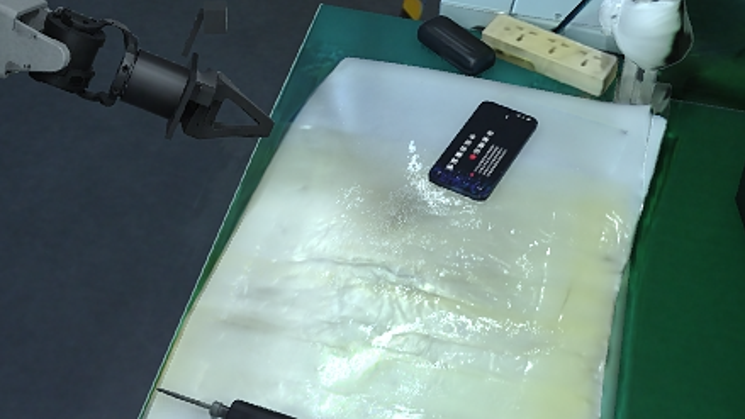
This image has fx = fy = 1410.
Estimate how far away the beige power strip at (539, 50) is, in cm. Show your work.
Physical span ≈ 17.6 cm
Opposite edges: (483, 29), (614, 79)
Span in the image = sqrt((614 - 483)^2 + (79 - 29)^2) = 140 px
Depth = focal length * physical span / span in the image = 1410 * 17.6 / 140 = 177.3 cm
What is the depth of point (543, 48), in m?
1.774
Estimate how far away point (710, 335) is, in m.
1.506
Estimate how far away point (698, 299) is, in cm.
154.3
